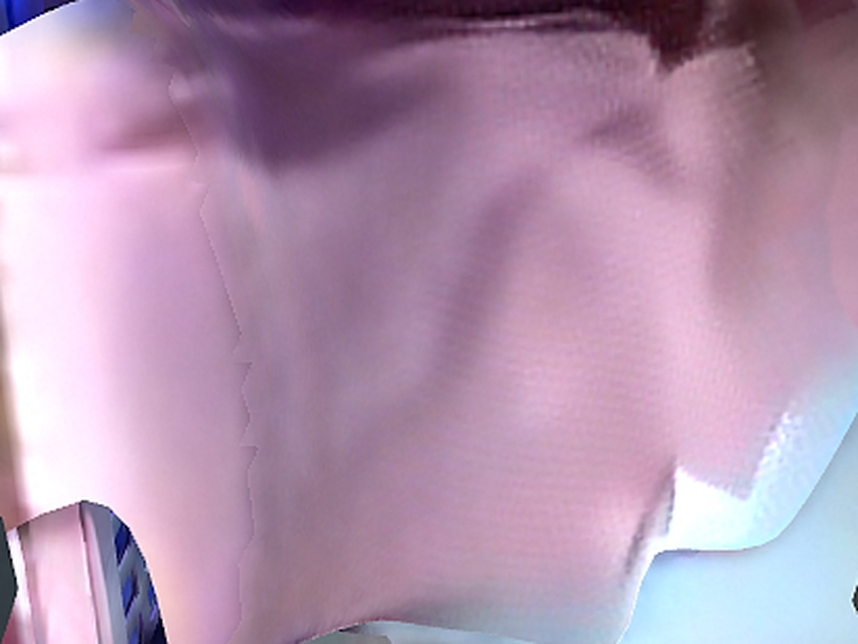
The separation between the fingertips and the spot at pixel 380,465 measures 26.7 centimetres.
